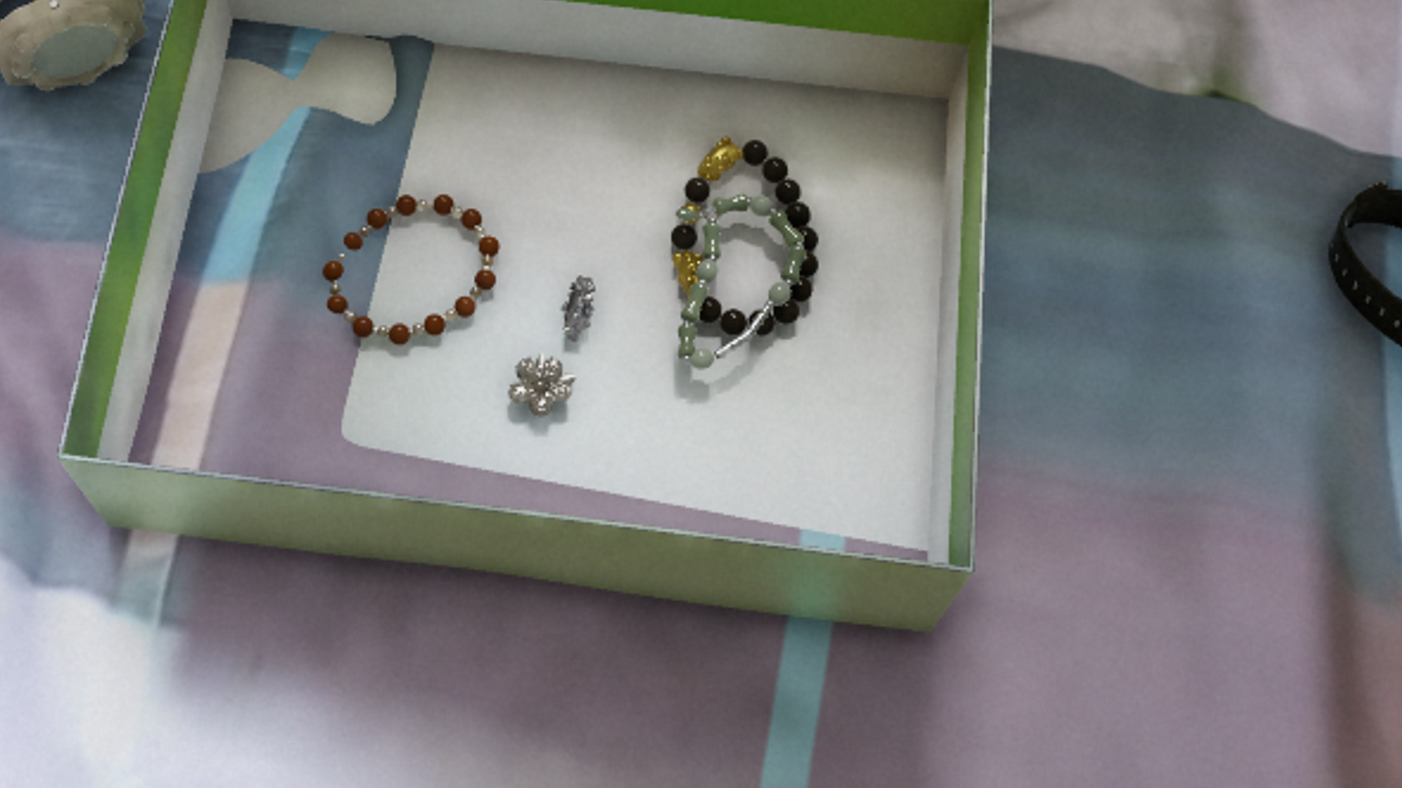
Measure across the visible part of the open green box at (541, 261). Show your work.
Physical size ≈ 28.6 cm
Opposite edges: (114, 211), (981, 313)
Size in pixels = sqrt((981 - 114)^2 + (313 - 211)^2) = 873 px
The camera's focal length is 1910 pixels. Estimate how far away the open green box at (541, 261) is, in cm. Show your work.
Depth = focal length * physical size / size in pixels = 1910 * 28.6 / 873 = 62.6 cm
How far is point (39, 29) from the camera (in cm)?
67.0
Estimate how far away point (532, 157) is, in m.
0.689
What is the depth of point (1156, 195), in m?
0.682
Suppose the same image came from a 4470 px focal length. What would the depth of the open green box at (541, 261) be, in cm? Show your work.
Depth = focal length * physical size / size in pixels = 4470 * 28.6 / 873 = 146.4 cm
